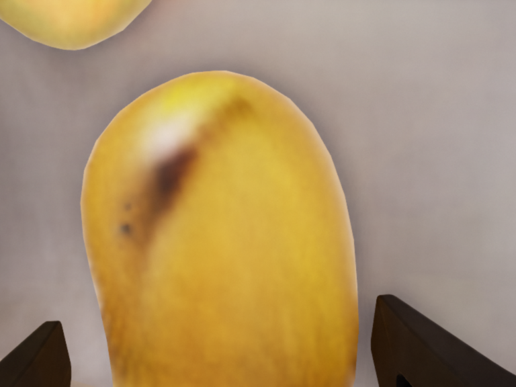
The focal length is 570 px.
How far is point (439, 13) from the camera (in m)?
0.105
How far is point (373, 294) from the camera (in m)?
0.127
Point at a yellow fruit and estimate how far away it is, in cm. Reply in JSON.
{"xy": [246, 223], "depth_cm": 8.2}
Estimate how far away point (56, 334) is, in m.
0.106
